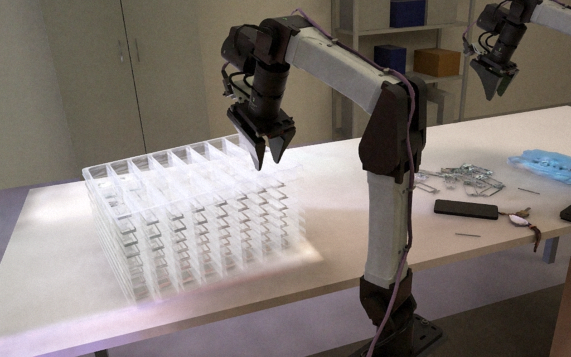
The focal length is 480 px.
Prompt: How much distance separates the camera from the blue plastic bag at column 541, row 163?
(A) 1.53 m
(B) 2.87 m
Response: (A) 1.53 m

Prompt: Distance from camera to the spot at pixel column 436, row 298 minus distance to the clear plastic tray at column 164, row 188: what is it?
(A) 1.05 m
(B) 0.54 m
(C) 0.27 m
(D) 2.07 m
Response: (A) 1.05 m

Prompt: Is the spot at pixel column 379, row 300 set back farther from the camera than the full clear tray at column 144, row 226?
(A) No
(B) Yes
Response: (A) No

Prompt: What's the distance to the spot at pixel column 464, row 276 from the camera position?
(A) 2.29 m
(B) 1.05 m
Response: (A) 2.29 m

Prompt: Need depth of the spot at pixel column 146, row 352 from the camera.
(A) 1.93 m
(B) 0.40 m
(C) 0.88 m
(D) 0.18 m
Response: (A) 1.93 m

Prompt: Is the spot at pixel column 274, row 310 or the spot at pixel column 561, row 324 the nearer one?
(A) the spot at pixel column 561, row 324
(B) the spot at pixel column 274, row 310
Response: (A) the spot at pixel column 561, row 324

